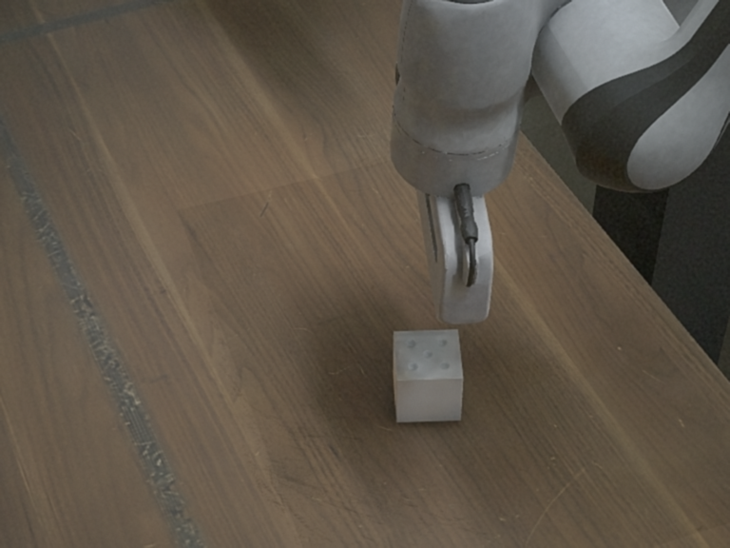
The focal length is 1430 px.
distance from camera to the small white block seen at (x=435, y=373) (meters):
1.1
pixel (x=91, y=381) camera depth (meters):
1.2
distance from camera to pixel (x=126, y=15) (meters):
1.6
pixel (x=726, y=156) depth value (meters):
1.7
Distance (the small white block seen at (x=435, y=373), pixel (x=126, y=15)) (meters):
0.7
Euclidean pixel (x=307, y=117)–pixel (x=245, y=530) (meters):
0.5
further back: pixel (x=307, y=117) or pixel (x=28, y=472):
pixel (x=307, y=117)
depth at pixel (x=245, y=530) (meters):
1.1
